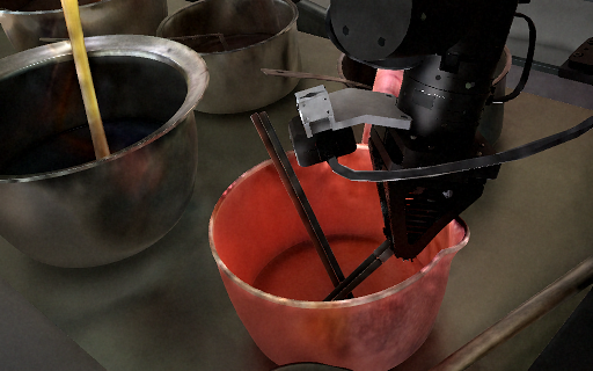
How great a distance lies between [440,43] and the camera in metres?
0.382

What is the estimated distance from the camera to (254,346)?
1.791 ft

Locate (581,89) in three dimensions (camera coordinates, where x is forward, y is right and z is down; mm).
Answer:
(1254, 528, -177)

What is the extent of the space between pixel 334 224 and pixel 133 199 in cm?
17.9

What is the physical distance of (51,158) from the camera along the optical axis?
708 mm

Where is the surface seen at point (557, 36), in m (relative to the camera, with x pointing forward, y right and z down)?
(1.568, 0.604, -0.344)

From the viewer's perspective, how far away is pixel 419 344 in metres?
0.510

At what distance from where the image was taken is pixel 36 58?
0.709 m

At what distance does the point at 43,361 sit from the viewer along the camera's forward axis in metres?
0.383

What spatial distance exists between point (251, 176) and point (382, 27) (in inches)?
9.09

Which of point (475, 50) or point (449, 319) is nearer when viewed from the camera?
point (475, 50)

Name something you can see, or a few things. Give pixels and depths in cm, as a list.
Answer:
- yellow-handled utensil [89, 91]: 69.9 cm
- long utensil handle [483, 343]: 48.3 cm
- black chopsticks [338, 273]: 53.1 cm
- black chopstick [309, 228]: 54.2 cm

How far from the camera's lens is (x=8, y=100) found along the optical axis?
0.698m

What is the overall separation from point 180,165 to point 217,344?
0.165 m

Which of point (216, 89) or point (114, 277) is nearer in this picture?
point (114, 277)

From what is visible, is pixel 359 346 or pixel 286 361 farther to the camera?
pixel 286 361

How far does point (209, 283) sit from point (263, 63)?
30.5cm

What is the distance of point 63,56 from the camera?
71.3 cm
